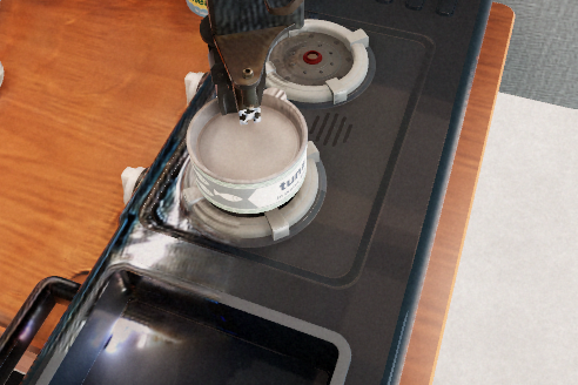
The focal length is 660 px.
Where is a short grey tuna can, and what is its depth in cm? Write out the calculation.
Pixel: (262, 161)
Endpoints: (191, 164), (307, 141)
Size in the image = √((307 - 191)² + (164 - 141)²) = 118 px
Real size ≈ 6.3 cm
Distance = focal length × real size / size in the image = 660 × 6.3 / 118 = 35.2 cm
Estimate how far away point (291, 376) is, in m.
0.348
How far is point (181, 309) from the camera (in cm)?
36.6
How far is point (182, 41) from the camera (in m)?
0.547
